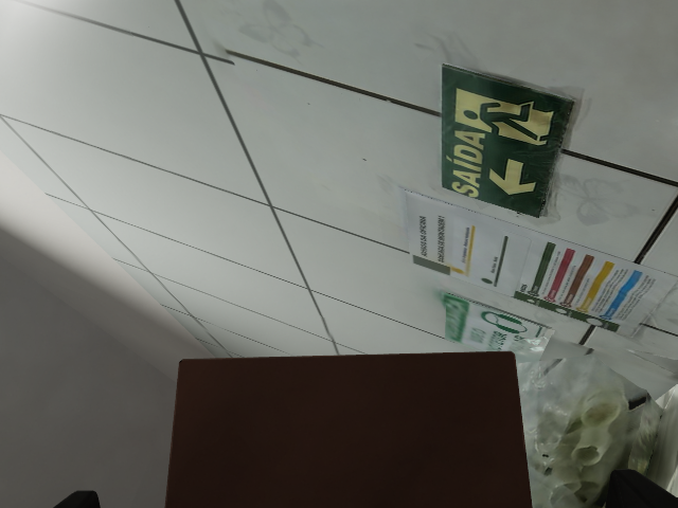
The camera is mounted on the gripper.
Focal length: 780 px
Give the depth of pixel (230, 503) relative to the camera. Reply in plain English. The distance between the lens and pixel (230, 503) is 4.8 in.
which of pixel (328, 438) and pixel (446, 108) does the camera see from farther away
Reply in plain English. Of pixel (328, 438) and pixel (446, 108), the one with the larger depth is pixel (446, 108).
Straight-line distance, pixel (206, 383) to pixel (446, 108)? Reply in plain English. Pixel (206, 383) and pixel (446, 108) sit about 22.2 in from each other.
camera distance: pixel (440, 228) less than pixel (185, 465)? Nope.
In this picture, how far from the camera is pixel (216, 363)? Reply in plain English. The estimated depth of pixel (216, 363) from the camera is 5.2 in.
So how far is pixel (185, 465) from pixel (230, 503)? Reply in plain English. The direct distance between pixel (185, 465) and pixel (230, 503) works out to 0.4 in.
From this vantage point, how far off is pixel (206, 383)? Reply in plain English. By my estimate, pixel (206, 383) is 5.1 in from the camera.
